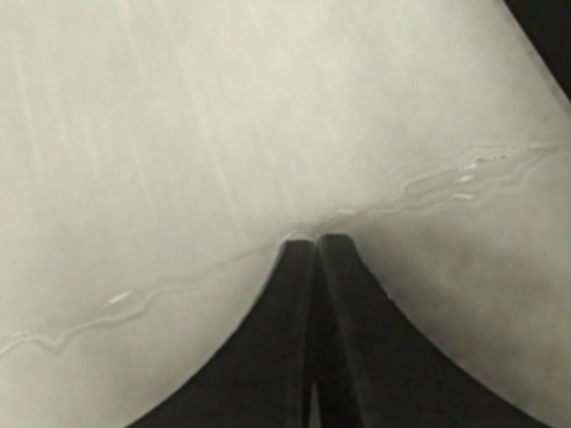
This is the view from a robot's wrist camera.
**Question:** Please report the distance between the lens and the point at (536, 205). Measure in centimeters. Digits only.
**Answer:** 13.9

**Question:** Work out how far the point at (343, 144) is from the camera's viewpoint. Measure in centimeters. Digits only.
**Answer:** 14.3

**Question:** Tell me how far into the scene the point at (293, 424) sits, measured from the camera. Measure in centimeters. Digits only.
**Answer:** 6.8

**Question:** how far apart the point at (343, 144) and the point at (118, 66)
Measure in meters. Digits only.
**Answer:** 0.056

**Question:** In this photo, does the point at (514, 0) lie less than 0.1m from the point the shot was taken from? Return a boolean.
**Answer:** false

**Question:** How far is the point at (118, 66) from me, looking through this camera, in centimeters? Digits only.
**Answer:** 15.1

